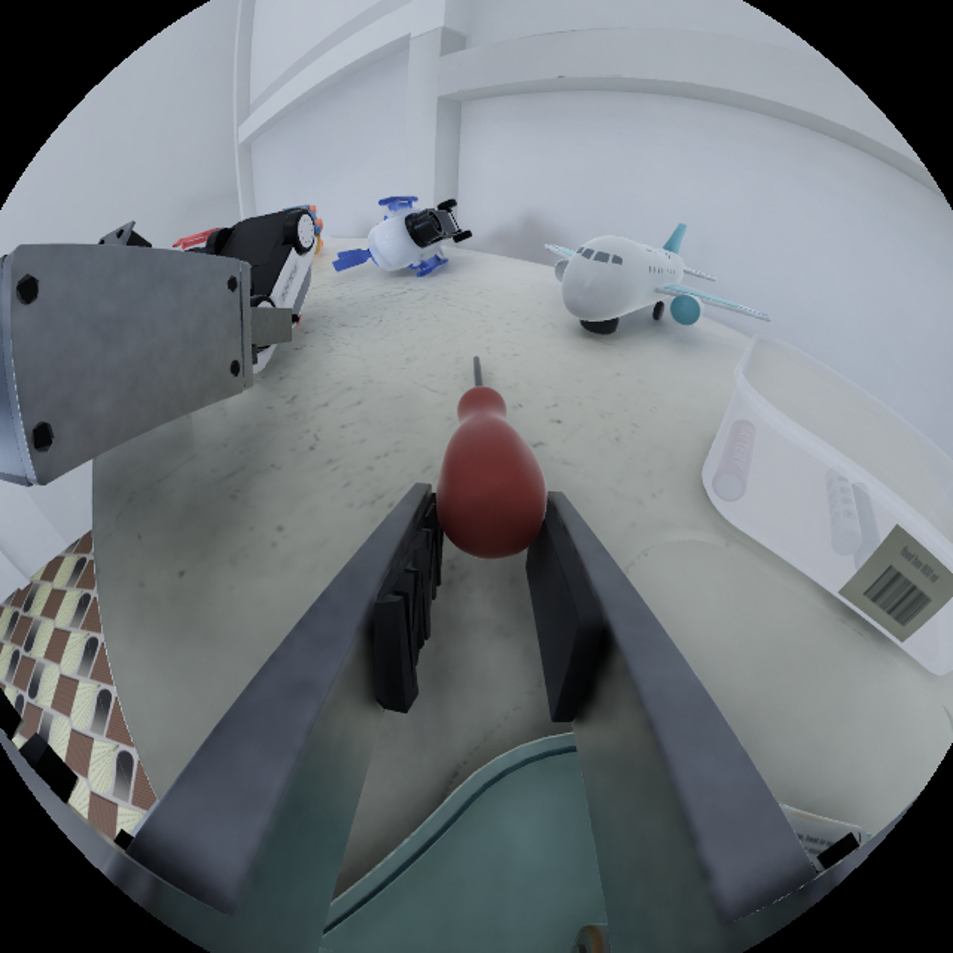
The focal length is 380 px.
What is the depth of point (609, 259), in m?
0.189
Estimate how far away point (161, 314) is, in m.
0.061
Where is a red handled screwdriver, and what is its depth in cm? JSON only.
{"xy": [486, 489], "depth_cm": 6.2}
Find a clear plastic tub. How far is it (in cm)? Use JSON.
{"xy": [888, 511], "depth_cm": 6.1}
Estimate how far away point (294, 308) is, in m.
0.214
